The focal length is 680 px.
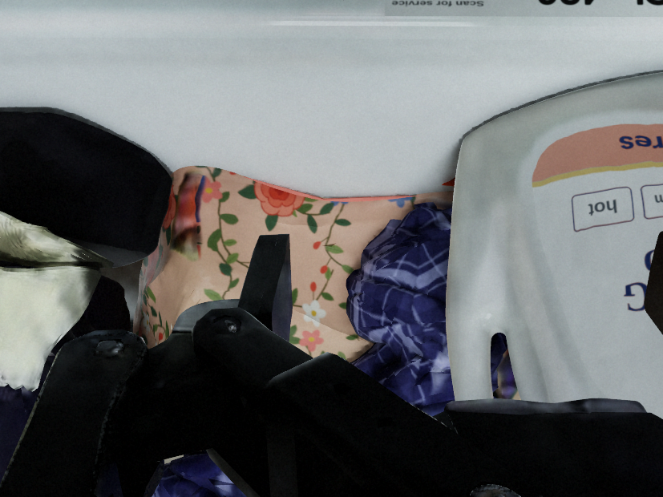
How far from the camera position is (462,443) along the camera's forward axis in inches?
3.26

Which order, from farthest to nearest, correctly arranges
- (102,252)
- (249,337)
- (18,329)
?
(102,252), (18,329), (249,337)

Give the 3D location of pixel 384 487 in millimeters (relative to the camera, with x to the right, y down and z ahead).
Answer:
(6, 28, 80)

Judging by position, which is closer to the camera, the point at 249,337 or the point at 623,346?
the point at 249,337

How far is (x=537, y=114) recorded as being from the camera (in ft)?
1.069

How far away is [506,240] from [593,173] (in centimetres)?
5.1

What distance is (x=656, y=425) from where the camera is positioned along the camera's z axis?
3.83 inches

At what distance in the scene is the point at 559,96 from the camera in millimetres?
322

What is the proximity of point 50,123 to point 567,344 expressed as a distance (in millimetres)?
267

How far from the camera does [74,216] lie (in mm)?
364

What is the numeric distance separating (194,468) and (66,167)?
0.618ft

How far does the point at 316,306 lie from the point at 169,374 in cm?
32.4

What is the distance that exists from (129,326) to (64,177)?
0.175 m

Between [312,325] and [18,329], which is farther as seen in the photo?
[312,325]

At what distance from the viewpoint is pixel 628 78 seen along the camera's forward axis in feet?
1.013

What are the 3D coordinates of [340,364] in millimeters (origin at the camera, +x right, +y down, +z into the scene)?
(1, 17, 98)

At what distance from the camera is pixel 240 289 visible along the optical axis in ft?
1.351

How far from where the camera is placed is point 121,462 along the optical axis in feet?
0.374

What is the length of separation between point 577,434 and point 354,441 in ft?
0.111

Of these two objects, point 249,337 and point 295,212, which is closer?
point 249,337

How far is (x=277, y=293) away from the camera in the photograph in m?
0.134

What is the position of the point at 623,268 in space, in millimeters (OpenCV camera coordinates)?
(121, 8, 279)

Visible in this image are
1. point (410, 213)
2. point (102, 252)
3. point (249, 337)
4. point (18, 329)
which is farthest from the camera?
point (410, 213)
